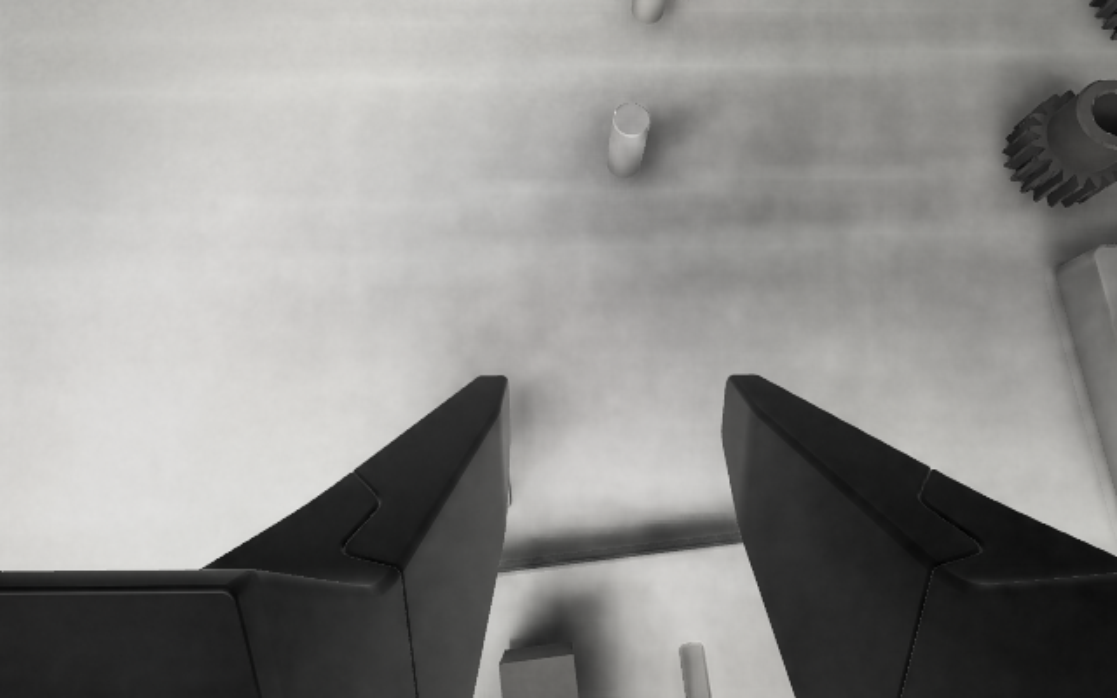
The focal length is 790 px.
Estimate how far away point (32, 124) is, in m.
0.177
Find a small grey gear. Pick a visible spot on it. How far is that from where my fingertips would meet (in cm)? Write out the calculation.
Where the fingertips would meet: at (615, 411), depth ~ 11.1 cm
Small grey gear: at (1060, 170), depth ~ 16.5 cm
Forward = object depth - fingertip depth = 16.5 - 11.1 = 5.4 cm
Right of the fingertips ~ 9.7 cm
Down from the fingertips ~ -4.6 cm
Straight-line distance = sqrt(forward**2 + right**2 + down**2) = sqrt(5.4**2 + 9.7**2 + (-4.6)**2) = 12.0 cm
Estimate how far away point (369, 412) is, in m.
0.163
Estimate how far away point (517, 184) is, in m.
0.174
